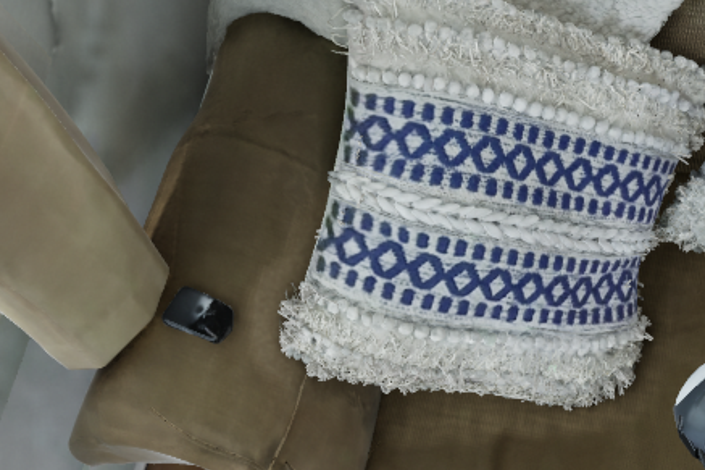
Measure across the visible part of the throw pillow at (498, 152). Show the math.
Actual span: about 43.9 cm
Endpoints: (441, 389), (533, 9)
Span in the image = sqrt((533 - 441)^2 + (389 - 9)^2) = 391 px
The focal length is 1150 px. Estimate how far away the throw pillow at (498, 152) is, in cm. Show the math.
Depth = focal length * actual span / span in the image = 1150 * 43.9 / 391 = 129.1 cm
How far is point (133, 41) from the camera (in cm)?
176.3
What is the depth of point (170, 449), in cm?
123.5
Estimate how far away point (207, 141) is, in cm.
138.0
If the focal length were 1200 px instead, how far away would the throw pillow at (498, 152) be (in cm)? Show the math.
Depth = focal length * actual span / span in the image = 1200 * 43.9 / 391 = 134.7 cm
